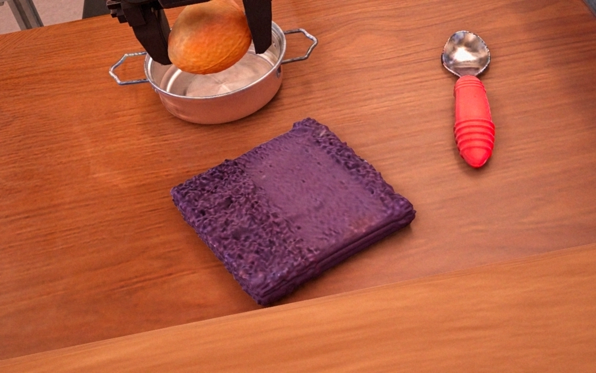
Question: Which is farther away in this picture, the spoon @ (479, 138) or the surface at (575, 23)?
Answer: surface at (575, 23)

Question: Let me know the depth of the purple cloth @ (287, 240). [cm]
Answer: 38.2

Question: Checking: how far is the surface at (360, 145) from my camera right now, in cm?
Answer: 45.3

